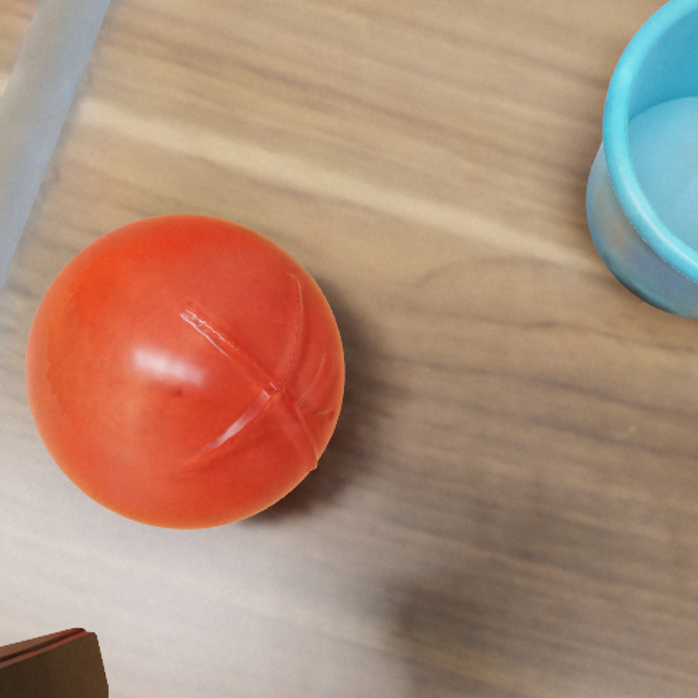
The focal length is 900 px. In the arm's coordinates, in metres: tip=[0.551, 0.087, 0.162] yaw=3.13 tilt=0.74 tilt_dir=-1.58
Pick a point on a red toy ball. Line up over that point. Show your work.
Red toy ball: at (240, 346)
Going straight down, the gripper lands at: (375, 597)
Gap right in the image ~ -0.027 m
Gap up in the image ~ 0.049 m
Image right, in the arm's axes = (cos(yaw), sin(yaw)) = (cos(3.13), sin(3.13)) = (-1.000, 0.012)
Image up, in the arm's axes = (-sin(yaw), cos(yaw)) = (-0.012, -1.000)
Move = gap right * image right + gap up * image up = -0.027 * (-1.000, 0.012) + 0.049 * (-0.012, -1.000) = (0.026, -0.049) m
Target = tip + move = (0.551, 0.087) + (0.026, -0.049) = (0.577, 0.038) m
Length of the move = sqrt(0.026**2 + (-0.049)**2) = 0.055 m
Lined up to begin with (within 0.02 m)? 0.055 >= 0.02, so no
